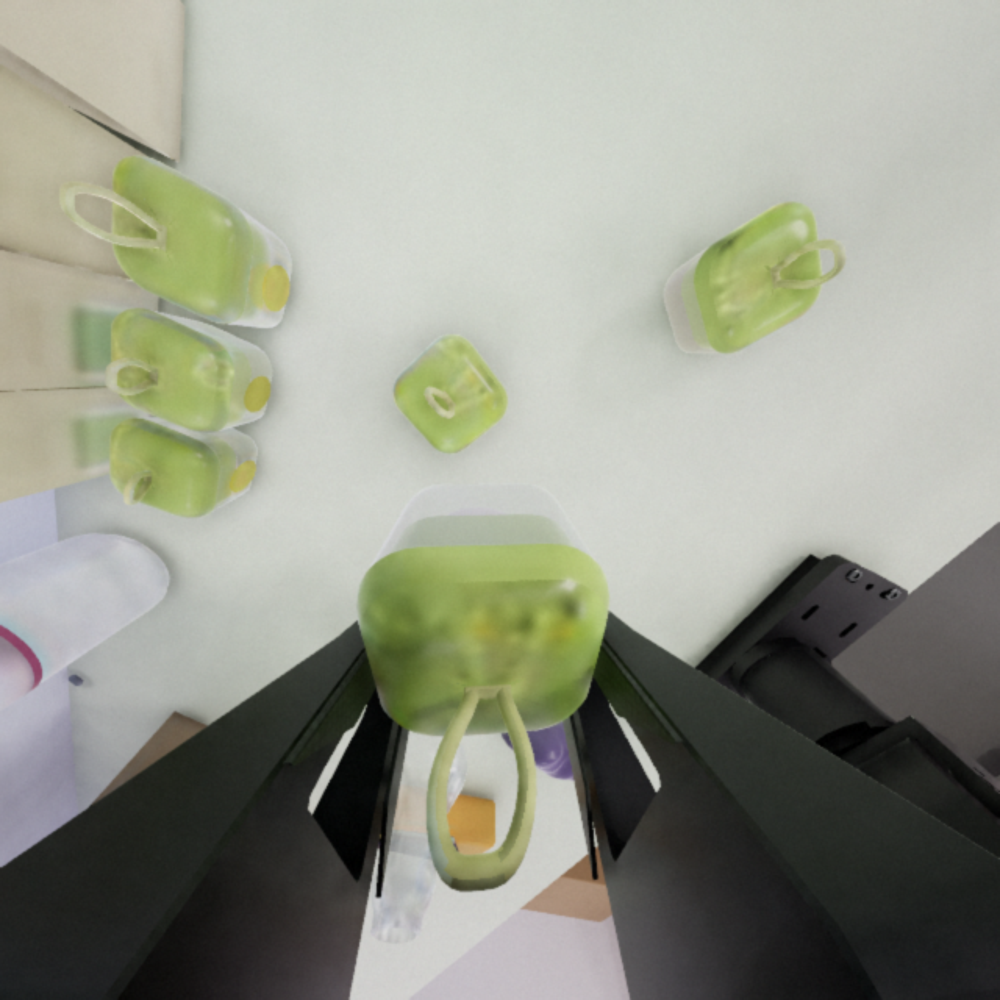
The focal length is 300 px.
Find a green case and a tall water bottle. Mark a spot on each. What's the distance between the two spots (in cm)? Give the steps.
Green case: at (522, 661), depth ≈ 5.0 cm
Tall water bottle: at (46, 635), depth ≈ 15.5 cm
Offset across the image ≈ 24.0 cm
Depth offset = 15.5 - 5.0 = 10.5 cm
Total distance = sqrt(offset across the image^2 + depth offset^2) = sqrt(24.0^2 + 10.5^2) = 26.2 cm
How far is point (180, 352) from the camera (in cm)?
12.8
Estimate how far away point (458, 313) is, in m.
0.163
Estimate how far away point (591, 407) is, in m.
0.183
